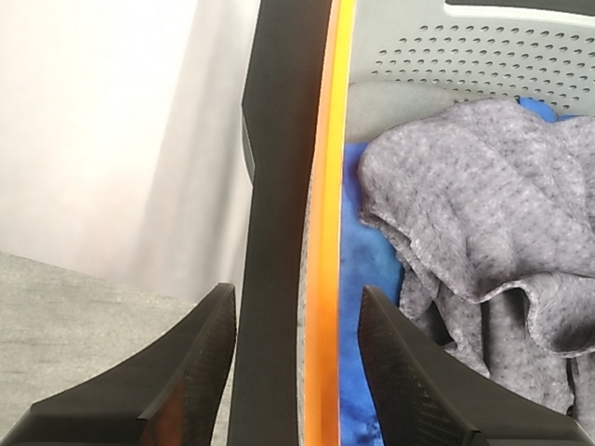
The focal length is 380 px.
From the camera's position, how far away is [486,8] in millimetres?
234

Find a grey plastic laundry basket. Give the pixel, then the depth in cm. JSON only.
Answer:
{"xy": [315, 368], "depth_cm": 11.4}

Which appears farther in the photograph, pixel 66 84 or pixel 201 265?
pixel 201 265

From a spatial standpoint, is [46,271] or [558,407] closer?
[558,407]

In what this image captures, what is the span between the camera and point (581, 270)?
7.81 inches

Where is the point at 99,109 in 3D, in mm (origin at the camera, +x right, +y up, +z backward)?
(-63, 36, -119)

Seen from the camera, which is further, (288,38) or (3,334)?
(3,334)

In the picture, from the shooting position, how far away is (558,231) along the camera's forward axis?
20.1cm

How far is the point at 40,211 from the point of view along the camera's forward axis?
0.098 meters

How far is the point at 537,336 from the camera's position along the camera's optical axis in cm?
18.0

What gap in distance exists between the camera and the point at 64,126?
102 millimetres

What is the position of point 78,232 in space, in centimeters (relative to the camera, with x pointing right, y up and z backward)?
(-6.9, -0.3, -11.8)

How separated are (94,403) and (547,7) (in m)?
0.527

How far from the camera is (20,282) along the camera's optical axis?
3.279ft

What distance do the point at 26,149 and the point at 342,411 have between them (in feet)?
0.670

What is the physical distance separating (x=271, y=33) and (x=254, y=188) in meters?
0.162

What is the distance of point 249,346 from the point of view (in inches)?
11.66

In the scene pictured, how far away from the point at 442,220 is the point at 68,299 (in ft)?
3.494
